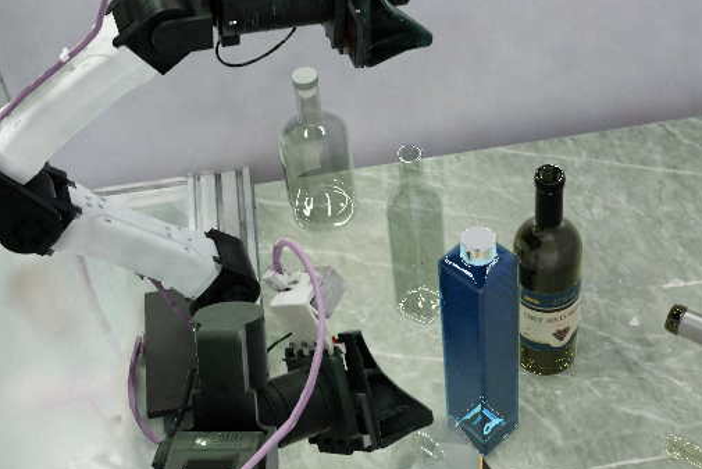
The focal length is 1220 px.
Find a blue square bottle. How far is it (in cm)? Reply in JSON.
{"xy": [471, 368], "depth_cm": 122.9}
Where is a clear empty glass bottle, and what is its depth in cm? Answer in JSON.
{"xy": [407, 198], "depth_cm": 133.1}
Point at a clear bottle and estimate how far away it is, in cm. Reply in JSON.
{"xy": [328, 146], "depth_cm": 148.8}
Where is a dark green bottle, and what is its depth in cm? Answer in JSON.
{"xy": [542, 265], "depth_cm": 126.1}
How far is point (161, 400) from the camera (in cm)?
140.9
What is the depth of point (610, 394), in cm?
136.9
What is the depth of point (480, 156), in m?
1.659
